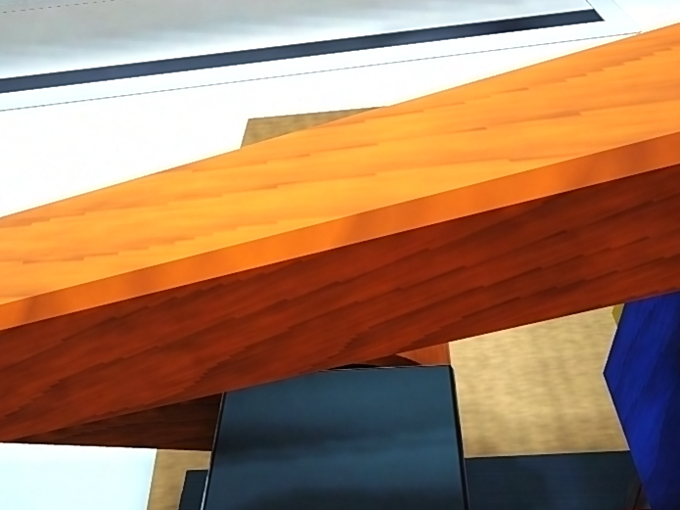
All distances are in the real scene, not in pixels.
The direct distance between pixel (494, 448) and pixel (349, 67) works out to 20.0cm.
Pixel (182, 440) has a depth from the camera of 10.4cm.
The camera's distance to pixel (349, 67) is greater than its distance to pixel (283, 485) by 21.8cm.
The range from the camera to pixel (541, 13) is 31.6cm.
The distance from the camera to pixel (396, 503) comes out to 7.2cm.
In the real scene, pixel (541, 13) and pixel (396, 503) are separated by 30.1cm, point to point.
